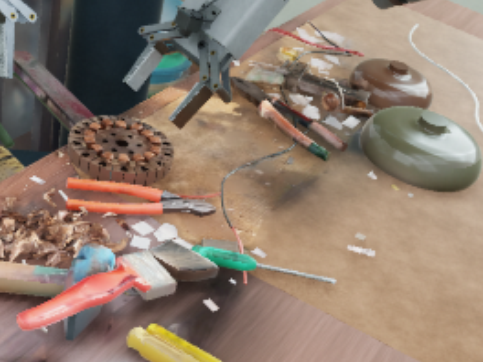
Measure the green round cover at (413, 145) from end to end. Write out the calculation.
Physical size ≈ 17.3 cm
Endpoints: (362, 128), (481, 168)
Size in pixels = √((481 − 362)² + (168 − 128)²) = 126 px
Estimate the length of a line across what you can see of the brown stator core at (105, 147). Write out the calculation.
Physical size ≈ 12.6 cm
Endpoints: (67, 143), (173, 156)
Size in pixels = √((173 − 67)² + (156 − 143)²) = 107 px
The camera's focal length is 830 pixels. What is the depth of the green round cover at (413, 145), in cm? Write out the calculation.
Depth = focal length × physical size ÷ size in pixels = 830 × 17.3 ÷ 126 = 114.0 cm
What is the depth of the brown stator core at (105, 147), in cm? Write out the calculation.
Depth = focal length × physical size ÷ size in pixels = 830 × 12.6 ÷ 107 = 97.7 cm
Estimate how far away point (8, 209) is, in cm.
87.8
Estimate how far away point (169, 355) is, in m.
0.748
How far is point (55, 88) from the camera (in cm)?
132.8
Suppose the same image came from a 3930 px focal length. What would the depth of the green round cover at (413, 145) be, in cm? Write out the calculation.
Depth = focal length × physical size ÷ size in pixels = 3930 × 17.3 ÷ 126 = 539.6 cm
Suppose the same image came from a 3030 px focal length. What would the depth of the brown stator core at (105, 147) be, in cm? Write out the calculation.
Depth = focal length × physical size ÷ size in pixels = 3030 × 12.6 ÷ 107 = 356.8 cm
